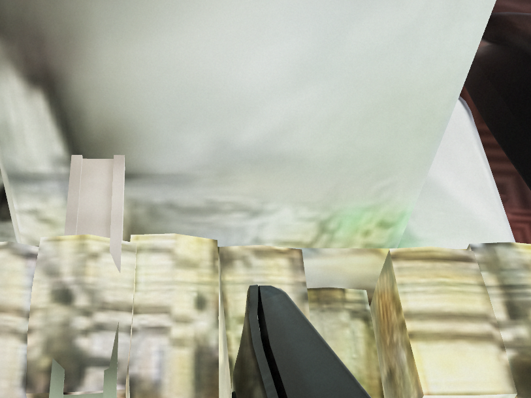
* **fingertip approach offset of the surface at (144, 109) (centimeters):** 8.9
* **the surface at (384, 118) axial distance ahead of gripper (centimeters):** 9.1
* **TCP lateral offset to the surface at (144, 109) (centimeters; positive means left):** -0.3
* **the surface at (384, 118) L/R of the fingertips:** right
